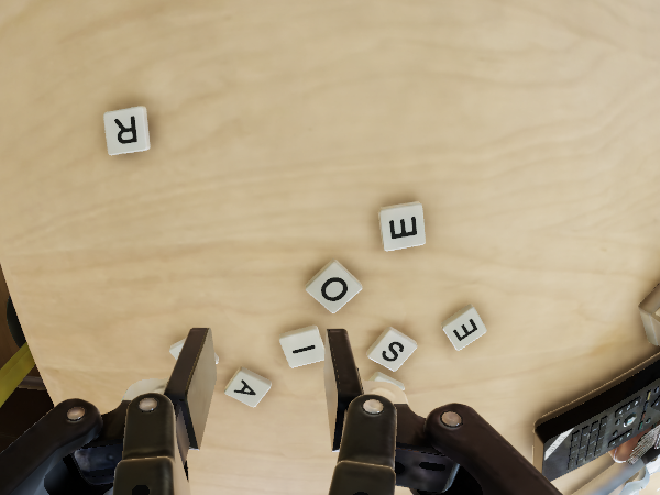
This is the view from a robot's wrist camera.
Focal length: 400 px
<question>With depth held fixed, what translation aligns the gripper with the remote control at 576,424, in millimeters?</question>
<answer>178 millimetres to the right, 76 millimetres down.</answer>
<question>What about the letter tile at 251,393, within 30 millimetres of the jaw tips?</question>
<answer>No.</answer>
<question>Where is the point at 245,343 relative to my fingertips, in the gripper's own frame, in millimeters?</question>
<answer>14 millimetres to the left, 28 millimetres down, 47 millimetres forward.</answer>
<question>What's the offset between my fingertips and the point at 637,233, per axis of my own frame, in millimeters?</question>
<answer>199 millimetres to the right, 36 millimetres up, 41 millimetres forward.</answer>
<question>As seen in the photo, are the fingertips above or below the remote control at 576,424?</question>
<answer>Above.</answer>
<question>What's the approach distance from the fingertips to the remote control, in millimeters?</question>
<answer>19 millimetres.</answer>
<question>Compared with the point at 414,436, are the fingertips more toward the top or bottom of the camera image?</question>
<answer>Top.</answer>
